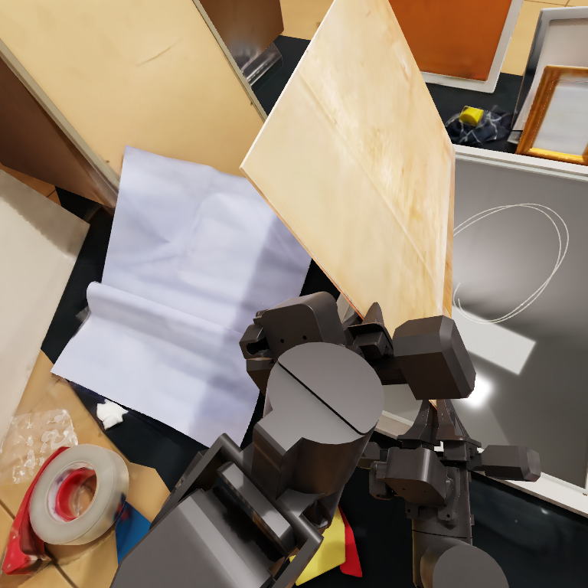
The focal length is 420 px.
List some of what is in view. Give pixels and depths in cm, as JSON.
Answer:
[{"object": "pale wooden board", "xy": [349, 202], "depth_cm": 40.1}, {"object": "tape roll", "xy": [61, 477], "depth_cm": 60.6}, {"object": "crumpled white tissue", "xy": [108, 409], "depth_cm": 68.3}, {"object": "patterned cloth", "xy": [466, 129], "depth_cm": 90.6}]

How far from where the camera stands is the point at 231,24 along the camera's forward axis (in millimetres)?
1071

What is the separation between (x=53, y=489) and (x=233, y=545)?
0.519m

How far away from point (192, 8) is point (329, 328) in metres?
0.801

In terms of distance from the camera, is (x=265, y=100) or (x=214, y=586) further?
(x=265, y=100)

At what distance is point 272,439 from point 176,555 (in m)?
0.088

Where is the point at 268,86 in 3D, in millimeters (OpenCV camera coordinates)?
(-70, -567, 1132)

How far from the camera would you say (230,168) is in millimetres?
893

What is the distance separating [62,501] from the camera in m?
0.600

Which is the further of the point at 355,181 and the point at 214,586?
the point at 355,181

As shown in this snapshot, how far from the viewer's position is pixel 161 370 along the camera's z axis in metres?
0.709

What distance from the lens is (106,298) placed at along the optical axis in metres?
0.760

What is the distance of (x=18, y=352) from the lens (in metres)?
0.747

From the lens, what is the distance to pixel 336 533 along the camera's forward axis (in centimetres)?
54.2

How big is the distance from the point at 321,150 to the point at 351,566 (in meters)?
0.501

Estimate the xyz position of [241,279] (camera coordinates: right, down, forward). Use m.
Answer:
(-0.099, -0.028, 0.784)

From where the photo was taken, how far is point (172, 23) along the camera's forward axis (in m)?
0.775

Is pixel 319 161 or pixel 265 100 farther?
pixel 265 100
